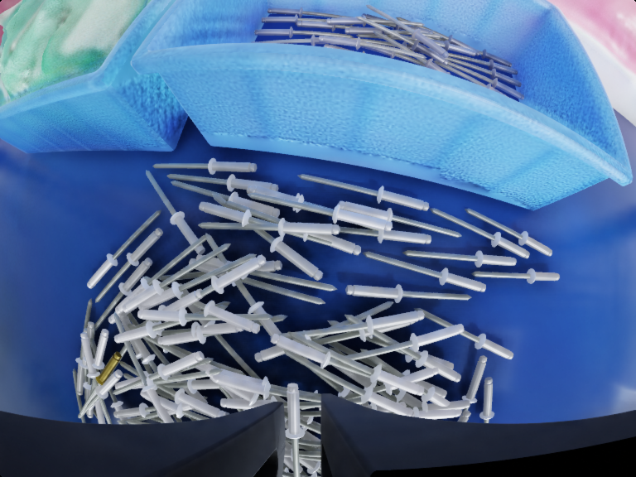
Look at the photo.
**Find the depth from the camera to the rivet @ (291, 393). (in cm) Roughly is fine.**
~7 centimetres

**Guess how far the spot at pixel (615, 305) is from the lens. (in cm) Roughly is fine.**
~8 centimetres

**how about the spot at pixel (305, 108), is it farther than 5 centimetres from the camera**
yes

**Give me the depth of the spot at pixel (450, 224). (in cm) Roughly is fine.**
~9 centimetres

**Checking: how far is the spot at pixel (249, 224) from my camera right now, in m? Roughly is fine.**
~0.08 metres

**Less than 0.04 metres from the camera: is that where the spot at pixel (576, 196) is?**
no

